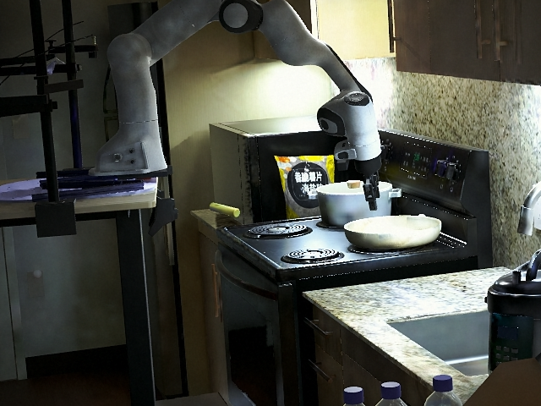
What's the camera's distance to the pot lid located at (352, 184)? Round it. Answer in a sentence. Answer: Seen from the camera, the pot lid located at (352, 184) lies at a depth of 4.0 meters.
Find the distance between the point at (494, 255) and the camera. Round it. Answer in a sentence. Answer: The distance from the camera to the point at (494, 255) is 3.6 meters.
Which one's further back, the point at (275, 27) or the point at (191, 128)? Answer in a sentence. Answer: In this photo, of the point at (275, 27) and the point at (191, 128), the more distant one is the point at (191, 128).
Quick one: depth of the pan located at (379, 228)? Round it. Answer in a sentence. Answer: The z-distance from the camera to the pan located at (379, 228) is 3.8 meters.
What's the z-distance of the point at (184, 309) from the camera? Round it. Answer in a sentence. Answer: In this image, the depth of the point at (184, 309) is roughly 5.0 meters.
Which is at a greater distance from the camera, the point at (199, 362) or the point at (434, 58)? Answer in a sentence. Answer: Looking at the point at (199, 362) and the point at (434, 58), the one further back is the point at (199, 362).
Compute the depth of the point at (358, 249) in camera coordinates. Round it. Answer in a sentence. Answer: The point at (358, 249) lies at roughly 3.7 meters from the camera.
